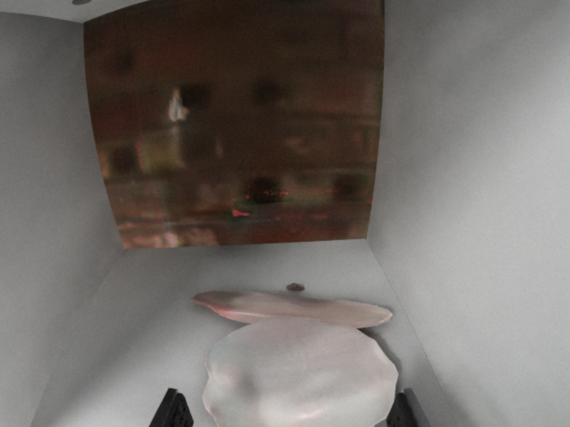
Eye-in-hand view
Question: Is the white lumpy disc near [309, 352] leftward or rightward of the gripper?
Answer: Right.

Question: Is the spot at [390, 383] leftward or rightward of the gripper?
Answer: Right.

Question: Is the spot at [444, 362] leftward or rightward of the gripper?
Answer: Right.

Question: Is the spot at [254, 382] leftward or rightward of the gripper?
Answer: Left.

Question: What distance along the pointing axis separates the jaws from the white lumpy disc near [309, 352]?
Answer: 4.8 centimetres.

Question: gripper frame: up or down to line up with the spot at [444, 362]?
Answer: Down.

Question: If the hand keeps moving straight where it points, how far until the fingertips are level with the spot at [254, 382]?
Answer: 2.9 centimetres.

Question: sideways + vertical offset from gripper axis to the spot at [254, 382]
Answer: 1.8 centimetres to the left, 1.2 centimetres down.

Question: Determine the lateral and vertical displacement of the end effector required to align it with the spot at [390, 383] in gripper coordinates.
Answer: 5.2 centimetres to the right, 1.3 centimetres down.

